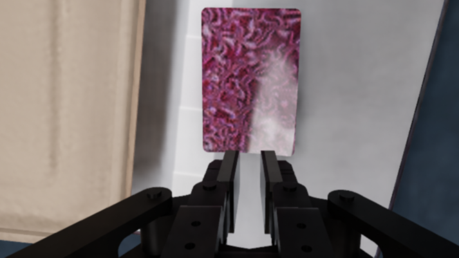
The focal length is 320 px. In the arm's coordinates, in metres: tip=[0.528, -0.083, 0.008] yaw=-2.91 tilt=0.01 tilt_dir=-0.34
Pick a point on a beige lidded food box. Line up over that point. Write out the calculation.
Beige lidded food box: at (134, 87)
Where the gripper would land: (251, 142)
Error right in the image ≈ -0.055 m
Error up in the image ≈ 0.041 m
Image right, in the arm's axes = (cos(yaw), sin(yaw)) = (cos(-2.91), sin(-2.91)) = (-0.973, -0.230)
Image up, in the arm's axes = (-sin(yaw), cos(yaw)) = (0.230, -0.973)
Move = error right × image right + error up × image up = -0.055 × (-0.973, -0.230) + 0.041 × (0.230, -0.973) = (0.063, -0.027) m
Target = tip + move = (0.528, -0.083) + (0.063, -0.027) = (0.591, -0.110) m
Length of the move = √(0.063² + (-0.027)²) = 0.069 m
Lined up before moving (within 0.02 m)? 0.069 ≥ 0.02, so no
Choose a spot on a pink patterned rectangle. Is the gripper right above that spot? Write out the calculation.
Pink patterned rectangle: at (257, 98)
Where the gripper would land: (251, 142)
Error right in the image ≈ 0.004 m
Error up in the image ≈ 0.028 m
Image right, in the arm's axes = (cos(yaw), sin(yaw)) = (cos(-2.91), sin(-2.91)) = (-0.973, -0.230)
Image up, in the arm's axes = (-sin(yaw), cos(yaw)) = (0.230, -0.973)
Move = error right × image right + error up × image up = 0.004 × (-0.973, -0.230) + 0.028 × (0.230, -0.973) = (0.003, -0.028) m
Target = tip + move = (0.528, -0.083) + (0.003, -0.028) = (0.531, -0.111) m
Length of the move = √(0.003² + (-0.028)²) = 0.028 m
Lined up (within 0.02 m)? 0.028 ≥ 0.02, so no
